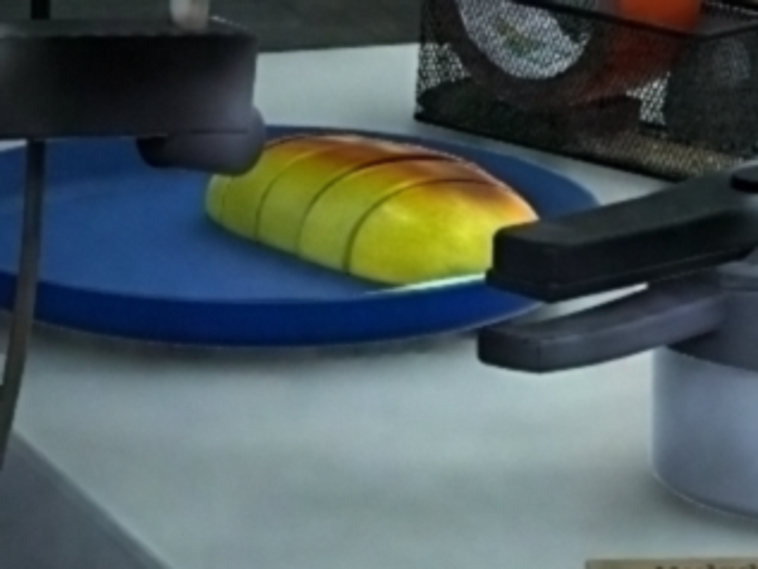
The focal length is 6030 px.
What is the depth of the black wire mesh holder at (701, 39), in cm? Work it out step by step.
Real size ~ 6.1 cm
Edge pixels: (604, 12), (604, 166)
Size in the image = 166 - 12 = 154 px
Distance from the camera = focal length * real size / size in the image = 6030 * 6.1 / 154 = 238.9 cm
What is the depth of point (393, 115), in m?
2.40
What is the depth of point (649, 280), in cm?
185.6
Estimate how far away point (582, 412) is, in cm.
202.3
